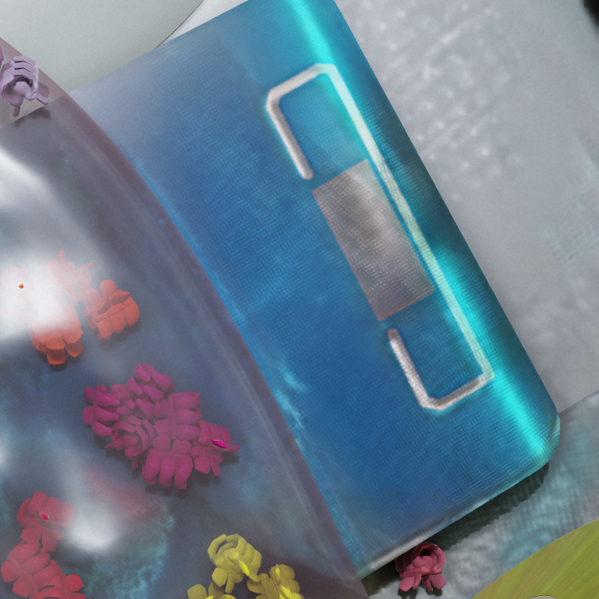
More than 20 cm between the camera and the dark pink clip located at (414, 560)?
yep
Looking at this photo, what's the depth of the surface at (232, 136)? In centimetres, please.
47.7
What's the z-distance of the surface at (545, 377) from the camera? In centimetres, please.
50.6
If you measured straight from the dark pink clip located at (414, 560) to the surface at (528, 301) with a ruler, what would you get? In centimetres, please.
7.6
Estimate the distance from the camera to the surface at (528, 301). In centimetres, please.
50.8
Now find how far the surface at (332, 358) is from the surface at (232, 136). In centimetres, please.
6.1
